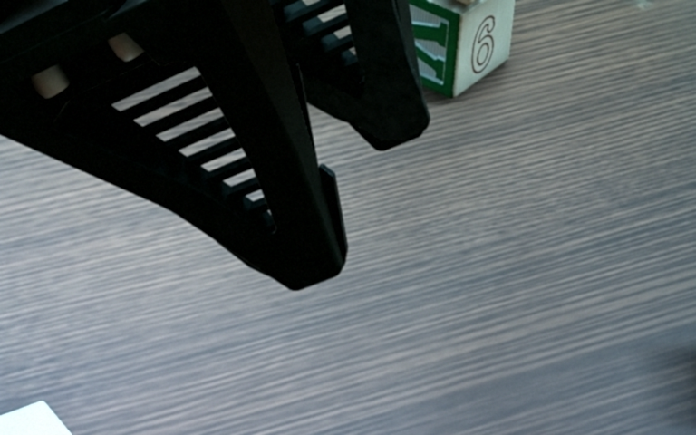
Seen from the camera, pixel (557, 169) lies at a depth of 67.9 cm.
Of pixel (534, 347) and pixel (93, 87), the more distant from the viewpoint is pixel (534, 347).
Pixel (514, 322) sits 62.1 cm from the camera.
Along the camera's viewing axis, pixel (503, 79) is 71.6 cm out.
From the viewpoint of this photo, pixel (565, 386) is 60.2 cm away.
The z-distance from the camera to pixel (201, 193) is 47.2 cm.
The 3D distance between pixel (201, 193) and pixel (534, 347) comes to 16.6 cm.
